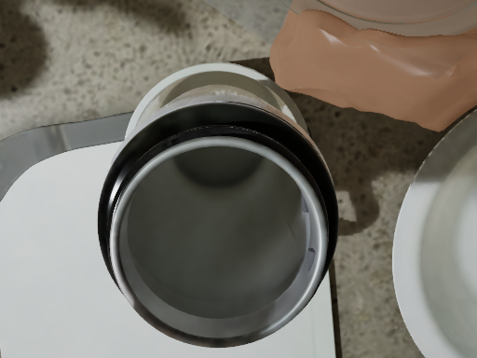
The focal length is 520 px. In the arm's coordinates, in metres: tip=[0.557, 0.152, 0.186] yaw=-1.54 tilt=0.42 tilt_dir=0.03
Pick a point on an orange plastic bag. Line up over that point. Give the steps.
Orange plastic bag: pixel (423, 89)
Going straight down, the gripper lands at: (230, 161)
Error right in the image ≈ 0.100 m
Error up in the image ≈ 0.049 m
Image right, in the arm's axes = (cos(yaw), sin(yaw)) = (cos(-1.54), sin(-1.54)) = (0.031, -1.000)
Image up, in the arm's axes = (-sin(yaw), cos(yaw)) = (1.000, 0.031)
Move = error right * image right + error up * image up = 0.100 * (0.031, -1.000) + 0.049 * (1.000, 0.031) = (0.052, -0.098) m
Goal = tip + move = (0.557, 0.152) + (0.052, -0.098) = (0.609, 0.054) m
Distance to move = sqrt(0.052^2 + (-0.098)^2) = 0.111 m
Already lined up (within 0.02 m)? 0.111 >= 0.02, so no
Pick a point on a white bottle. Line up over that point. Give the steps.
White bottle: pixel (228, 204)
Going straight down, the gripper lands at: (230, 161)
Error right in the image ≈ -0.001 m
Error up in the image ≈ -0.015 m
Image right, in the arm's axes = (cos(yaw), sin(yaw)) = (cos(-1.54), sin(-1.54)) = (0.031, -1.000)
Image up, in the arm's axes = (-sin(yaw), cos(yaw)) = (1.000, 0.031)
Move = error right * image right + error up * image up = -0.001 * (0.031, -1.000) + (-0.015) * (1.000, 0.031) = (-0.015, 0.001) m
Goal = tip + move = (0.557, 0.152) + (-0.015, 0.001) = (0.542, 0.153) m
Distance to move = sqrt((-0.015)^2 + 0.001^2) = 0.015 m
Already lined up (within 0.02 m)? 0.015 < 0.02, so yes
